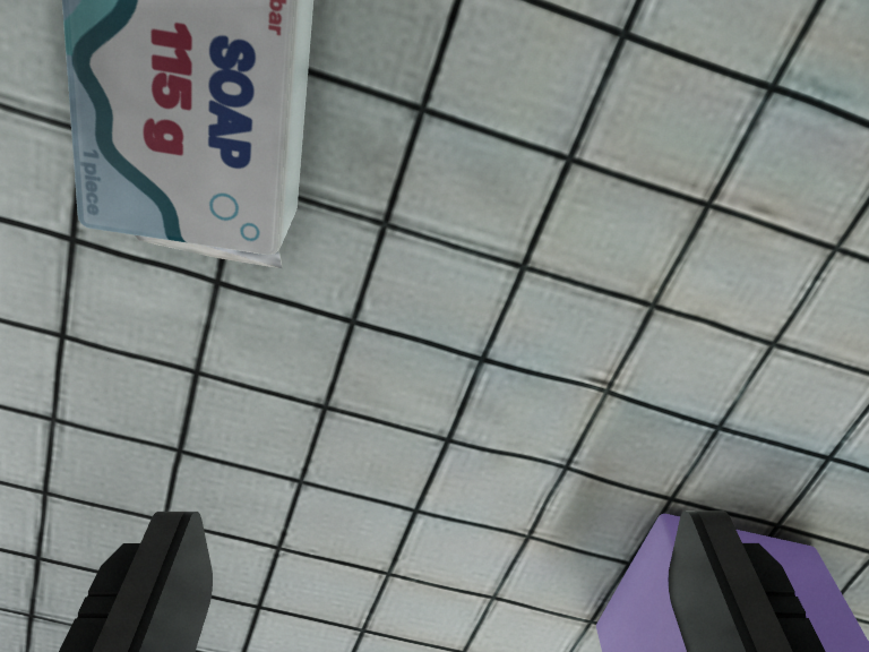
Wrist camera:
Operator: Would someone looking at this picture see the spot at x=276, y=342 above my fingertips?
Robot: Yes.
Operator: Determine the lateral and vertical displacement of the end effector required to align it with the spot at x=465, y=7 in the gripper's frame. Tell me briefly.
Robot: About 0.3 inches to the right and 3.0 inches up.
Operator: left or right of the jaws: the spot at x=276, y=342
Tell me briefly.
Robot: Left!
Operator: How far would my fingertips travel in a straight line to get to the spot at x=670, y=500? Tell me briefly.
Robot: 7.1 inches in a straight line.
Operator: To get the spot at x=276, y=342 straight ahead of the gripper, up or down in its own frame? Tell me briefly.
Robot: It's down in the gripper's frame.
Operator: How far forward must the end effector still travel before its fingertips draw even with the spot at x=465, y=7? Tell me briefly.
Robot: 4.6 inches or so.
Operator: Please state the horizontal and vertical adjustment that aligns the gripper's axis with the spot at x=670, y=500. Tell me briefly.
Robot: Shift 3.6 inches to the right and 4.1 inches down.
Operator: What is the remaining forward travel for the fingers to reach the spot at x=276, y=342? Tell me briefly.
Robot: 4.6 inches.
